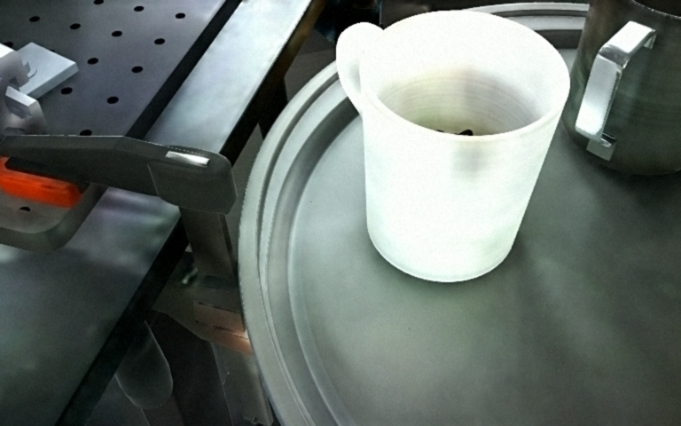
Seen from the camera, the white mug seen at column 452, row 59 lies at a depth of 11.4 in.
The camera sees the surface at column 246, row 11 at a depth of 16.7 in.
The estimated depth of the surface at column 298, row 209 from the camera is 12.6 in.
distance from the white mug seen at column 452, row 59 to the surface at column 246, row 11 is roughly 7.0 in
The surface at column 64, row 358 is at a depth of 10.6 in.
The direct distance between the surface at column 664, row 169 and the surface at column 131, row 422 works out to 36.6 in.
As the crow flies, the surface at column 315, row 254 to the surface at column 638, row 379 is 5.3 in.
